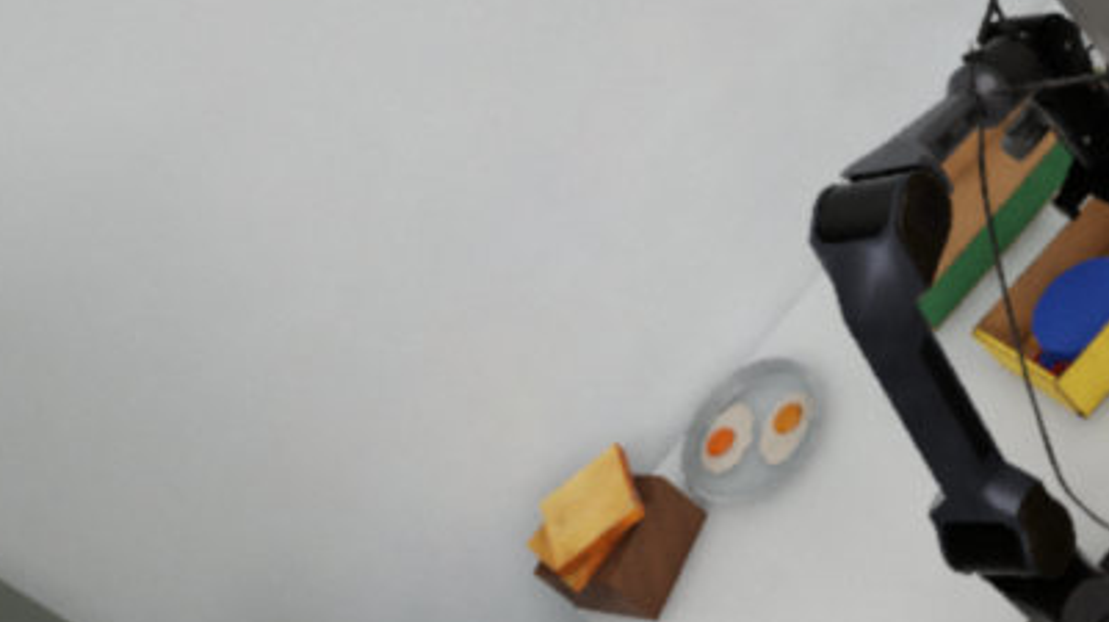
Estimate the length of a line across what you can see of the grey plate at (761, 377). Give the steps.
True span ~ 18.1 cm
Edge pixels: (691, 490), (809, 372)
Apparent span = sqrt((809 - 691)**2 + (490 - 372)**2) = 167 px
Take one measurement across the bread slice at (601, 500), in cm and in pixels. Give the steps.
True span ~ 11.7 cm
Edge pixels: (548, 543), (632, 476)
Apparent span = sqrt((632 - 548)**2 + (543 - 476)**2) = 107 px
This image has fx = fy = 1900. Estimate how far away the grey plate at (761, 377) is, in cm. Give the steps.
Distance from the camera = focal length * true span / apparent span = 1900 * 18.1 / 167 = 205.9 cm
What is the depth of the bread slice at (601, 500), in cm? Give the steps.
Distance from the camera = focal length * true span / apparent span = 1900 * 11.7 / 107 = 207.8 cm
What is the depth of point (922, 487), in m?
1.844
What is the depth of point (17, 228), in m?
1.774
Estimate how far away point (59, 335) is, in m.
1.823
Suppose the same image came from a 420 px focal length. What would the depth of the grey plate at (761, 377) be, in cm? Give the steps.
Distance from the camera = focal length * true span / apparent span = 420 * 18.1 / 167 = 45.5 cm
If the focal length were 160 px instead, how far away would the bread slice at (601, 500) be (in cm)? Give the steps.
Distance from the camera = focal length * true span / apparent span = 160 * 11.7 / 107 = 17.5 cm
